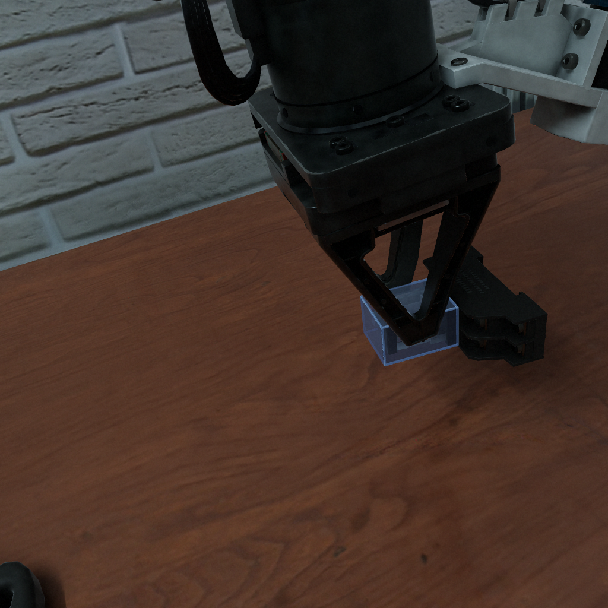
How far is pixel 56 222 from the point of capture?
0.61 metres

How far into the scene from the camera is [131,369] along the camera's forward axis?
38.9 cm

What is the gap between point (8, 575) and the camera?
0.26 metres

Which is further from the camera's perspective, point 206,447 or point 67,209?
point 67,209

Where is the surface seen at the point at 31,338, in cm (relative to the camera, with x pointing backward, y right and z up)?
(-43.5, -18.6, -2.4)

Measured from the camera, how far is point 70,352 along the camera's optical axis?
414 millimetres

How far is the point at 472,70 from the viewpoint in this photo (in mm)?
204

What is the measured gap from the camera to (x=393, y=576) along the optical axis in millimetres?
250

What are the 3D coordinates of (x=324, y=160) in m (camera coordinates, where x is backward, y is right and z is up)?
(-0.189, 0.006, 0.042)

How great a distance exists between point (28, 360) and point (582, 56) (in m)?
0.36

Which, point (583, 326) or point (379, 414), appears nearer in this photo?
point (379, 414)

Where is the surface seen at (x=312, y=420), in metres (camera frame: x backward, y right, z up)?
(-0.328, 0.004, -0.060)

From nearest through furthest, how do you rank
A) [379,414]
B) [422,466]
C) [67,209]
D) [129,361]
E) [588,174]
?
[422,466] → [379,414] → [129,361] → [588,174] → [67,209]

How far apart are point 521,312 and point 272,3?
0.494 ft

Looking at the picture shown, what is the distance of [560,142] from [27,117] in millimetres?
472

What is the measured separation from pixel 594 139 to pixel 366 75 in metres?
0.10

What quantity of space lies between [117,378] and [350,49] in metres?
0.26

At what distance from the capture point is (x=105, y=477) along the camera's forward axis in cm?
31.8

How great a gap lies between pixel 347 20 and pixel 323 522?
199 mm

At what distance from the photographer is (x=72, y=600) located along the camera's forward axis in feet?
0.86

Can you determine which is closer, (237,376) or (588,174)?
(237,376)

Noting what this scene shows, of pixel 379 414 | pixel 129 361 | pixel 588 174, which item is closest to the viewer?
pixel 379 414

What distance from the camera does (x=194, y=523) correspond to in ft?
0.94
